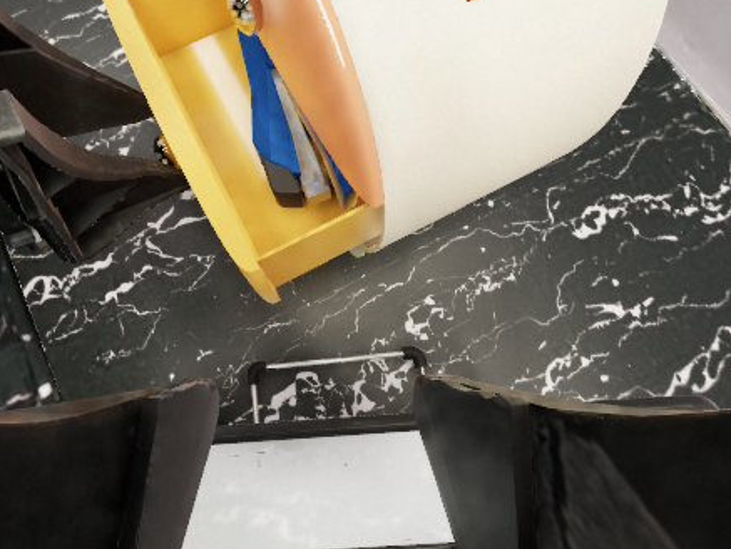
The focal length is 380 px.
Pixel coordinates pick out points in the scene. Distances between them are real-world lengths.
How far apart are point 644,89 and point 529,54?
35.9cm

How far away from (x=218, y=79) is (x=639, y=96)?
43.2 cm

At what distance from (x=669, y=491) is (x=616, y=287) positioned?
41.1cm

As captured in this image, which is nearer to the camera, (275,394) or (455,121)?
(455,121)

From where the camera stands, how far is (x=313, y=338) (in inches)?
13.90

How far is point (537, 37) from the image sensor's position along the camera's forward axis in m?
0.179

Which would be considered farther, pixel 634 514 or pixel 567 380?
pixel 567 380

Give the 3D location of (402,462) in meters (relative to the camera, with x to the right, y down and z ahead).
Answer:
(0.016, 0.091, 0.188)

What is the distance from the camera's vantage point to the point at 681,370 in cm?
39.0

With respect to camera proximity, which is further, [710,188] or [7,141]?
[710,188]

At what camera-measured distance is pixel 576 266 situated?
0.399 m

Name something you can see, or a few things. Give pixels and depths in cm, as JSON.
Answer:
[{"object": "stand", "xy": [419, 354], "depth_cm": 35.0}]

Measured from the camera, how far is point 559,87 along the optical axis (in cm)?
20.1

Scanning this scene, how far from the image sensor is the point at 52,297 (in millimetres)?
329

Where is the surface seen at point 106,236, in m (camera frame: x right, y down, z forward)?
(-0.151, -0.022, 0.202)

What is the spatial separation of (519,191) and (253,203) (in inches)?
10.72

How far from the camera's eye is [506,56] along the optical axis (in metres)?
0.177

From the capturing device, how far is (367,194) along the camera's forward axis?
18.8 cm
